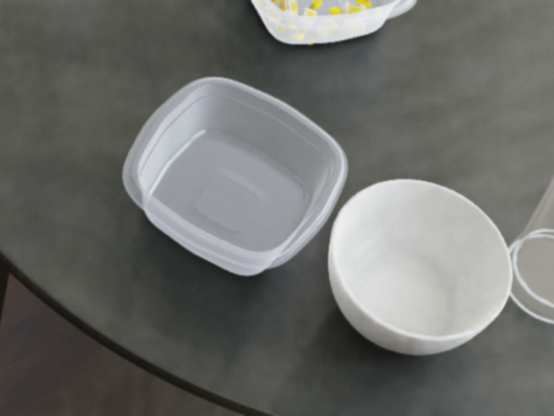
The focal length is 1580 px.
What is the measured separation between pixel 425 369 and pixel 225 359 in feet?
0.578

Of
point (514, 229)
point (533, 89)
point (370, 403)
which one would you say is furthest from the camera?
point (533, 89)

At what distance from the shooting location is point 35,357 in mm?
2146

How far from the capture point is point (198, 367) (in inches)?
52.43

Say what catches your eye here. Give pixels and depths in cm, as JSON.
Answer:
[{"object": "white bowl", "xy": [398, 249], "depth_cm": 142.4}, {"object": "empty clear lunch box", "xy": [198, 187], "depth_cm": 143.4}]

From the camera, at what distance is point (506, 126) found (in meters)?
1.544

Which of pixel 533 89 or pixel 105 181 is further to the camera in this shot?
pixel 533 89

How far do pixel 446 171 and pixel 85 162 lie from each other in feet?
1.122

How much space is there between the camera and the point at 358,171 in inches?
58.23

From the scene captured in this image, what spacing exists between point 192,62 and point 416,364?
14.61 inches

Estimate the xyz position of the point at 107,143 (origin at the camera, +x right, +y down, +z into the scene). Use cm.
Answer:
(-15.5, -5.9, 144.4)

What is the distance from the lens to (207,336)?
1350 mm

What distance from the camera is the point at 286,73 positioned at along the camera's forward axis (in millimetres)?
1530

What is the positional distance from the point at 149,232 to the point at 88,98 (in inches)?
6.10

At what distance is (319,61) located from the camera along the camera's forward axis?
1547 millimetres

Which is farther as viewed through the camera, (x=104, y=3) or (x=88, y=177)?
(x=104, y=3)

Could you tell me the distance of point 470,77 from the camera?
157.1 cm

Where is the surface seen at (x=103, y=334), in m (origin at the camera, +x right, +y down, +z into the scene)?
(-0.146, 0.107, 1.333)
